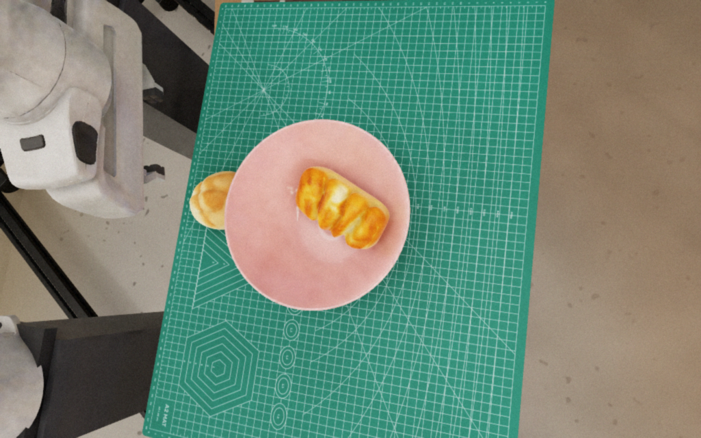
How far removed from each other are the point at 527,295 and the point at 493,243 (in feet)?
0.22

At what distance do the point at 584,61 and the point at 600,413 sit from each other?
951 mm

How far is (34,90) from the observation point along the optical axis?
0.31 meters

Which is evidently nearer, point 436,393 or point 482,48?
point 436,393

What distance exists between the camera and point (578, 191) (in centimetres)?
122.6

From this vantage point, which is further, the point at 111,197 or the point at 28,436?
the point at 28,436

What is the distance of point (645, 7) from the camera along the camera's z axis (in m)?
1.26

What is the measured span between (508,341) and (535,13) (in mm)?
391

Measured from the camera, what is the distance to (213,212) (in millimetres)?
553

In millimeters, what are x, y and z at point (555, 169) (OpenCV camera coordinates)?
(572, -138, 1247)

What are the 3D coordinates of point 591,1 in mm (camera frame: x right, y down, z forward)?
(697, -629, 1295)

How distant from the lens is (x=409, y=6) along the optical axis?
58.0cm

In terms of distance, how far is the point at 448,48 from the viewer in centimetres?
56.0

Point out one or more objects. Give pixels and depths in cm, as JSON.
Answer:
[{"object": "golden brown bread", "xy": [319, 190], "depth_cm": 50.7}]

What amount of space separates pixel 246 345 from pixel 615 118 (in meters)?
1.18

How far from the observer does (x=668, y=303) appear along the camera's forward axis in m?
1.14

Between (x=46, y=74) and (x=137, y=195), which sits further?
(x=137, y=195)

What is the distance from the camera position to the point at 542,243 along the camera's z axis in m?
1.23
